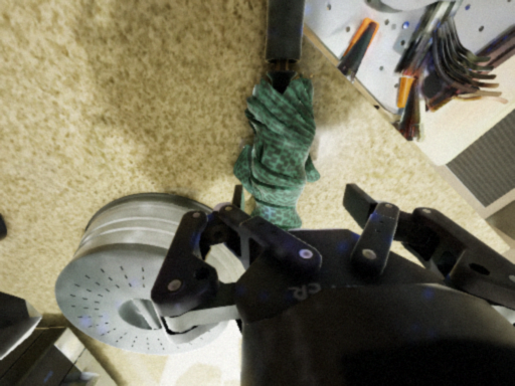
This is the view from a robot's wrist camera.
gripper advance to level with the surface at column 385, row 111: 20.8cm
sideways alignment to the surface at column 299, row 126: right by 0.7cm
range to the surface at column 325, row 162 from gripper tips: 9.1cm
